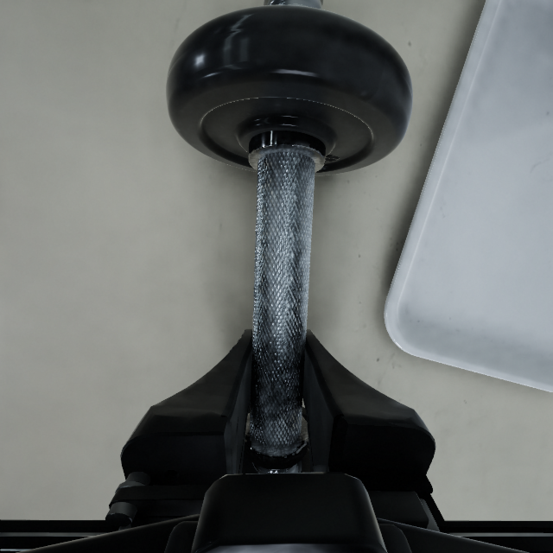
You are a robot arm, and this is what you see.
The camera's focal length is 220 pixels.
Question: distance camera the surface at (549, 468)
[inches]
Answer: It's 7.3 inches away.

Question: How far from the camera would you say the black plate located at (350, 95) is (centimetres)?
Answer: Depth: 5.8 centimetres.

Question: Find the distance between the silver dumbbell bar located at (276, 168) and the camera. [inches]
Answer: 3.4 inches from the camera.

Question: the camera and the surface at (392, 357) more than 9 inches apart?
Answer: No

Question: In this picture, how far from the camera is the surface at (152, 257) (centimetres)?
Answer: It's roughly 14.1 centimetres from the lens.

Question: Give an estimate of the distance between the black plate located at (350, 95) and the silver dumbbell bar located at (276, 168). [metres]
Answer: It's about 0.034 metres.

